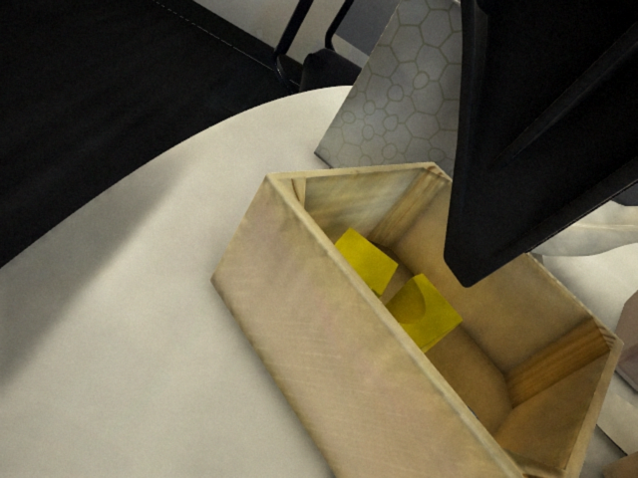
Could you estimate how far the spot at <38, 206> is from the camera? 106.9 centimetres
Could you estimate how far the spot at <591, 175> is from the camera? 10.4 centimetres
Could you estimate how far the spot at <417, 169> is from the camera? 22.7 centimetres
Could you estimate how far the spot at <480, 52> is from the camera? 11.3 centimetres
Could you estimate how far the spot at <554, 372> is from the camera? 20.5 centimetres
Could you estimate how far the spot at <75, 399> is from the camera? 12.7 centimetres
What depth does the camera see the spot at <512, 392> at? 22.2 centimetres
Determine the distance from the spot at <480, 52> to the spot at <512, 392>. 18.1 centimetres
